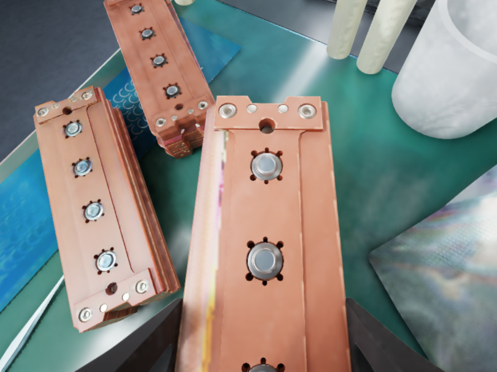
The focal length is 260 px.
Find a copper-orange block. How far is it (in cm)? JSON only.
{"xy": [134, 23], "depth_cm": 26.2}
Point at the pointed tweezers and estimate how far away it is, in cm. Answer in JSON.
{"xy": [16, 342], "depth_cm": 19.7}
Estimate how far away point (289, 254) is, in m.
0.098
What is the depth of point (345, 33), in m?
0.267
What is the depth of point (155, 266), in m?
0.178
